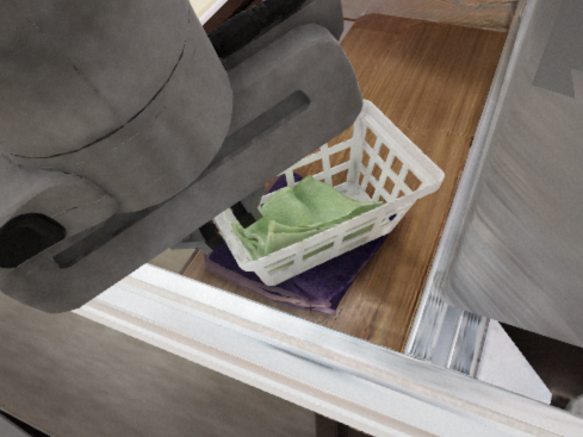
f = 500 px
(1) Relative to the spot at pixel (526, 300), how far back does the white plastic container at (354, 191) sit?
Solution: 13.5 centimetres
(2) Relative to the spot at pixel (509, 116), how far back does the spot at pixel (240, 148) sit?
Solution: 4.2 centimetres
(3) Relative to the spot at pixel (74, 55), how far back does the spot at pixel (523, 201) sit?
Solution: 9.3 centimetres
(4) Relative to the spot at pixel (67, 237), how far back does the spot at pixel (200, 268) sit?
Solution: 18.5 centimetres
